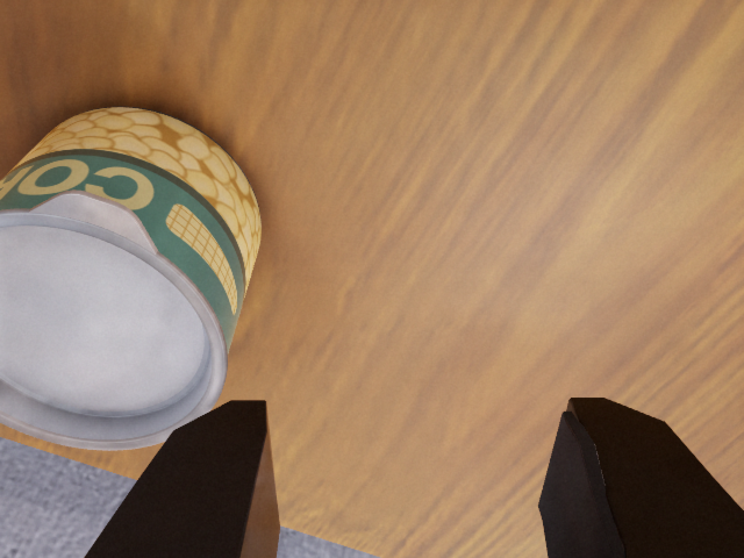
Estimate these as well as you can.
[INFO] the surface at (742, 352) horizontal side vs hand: Right.
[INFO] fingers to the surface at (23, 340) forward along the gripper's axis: 5.1 centimetres.
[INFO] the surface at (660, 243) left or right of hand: Right.
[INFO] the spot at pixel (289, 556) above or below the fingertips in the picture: Below.
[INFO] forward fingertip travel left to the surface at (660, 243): 9.8 centimetres.
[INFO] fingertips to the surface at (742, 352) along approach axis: 9.7 centimetres.
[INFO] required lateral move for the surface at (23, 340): Left.
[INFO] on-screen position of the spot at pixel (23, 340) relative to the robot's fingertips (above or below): Above.
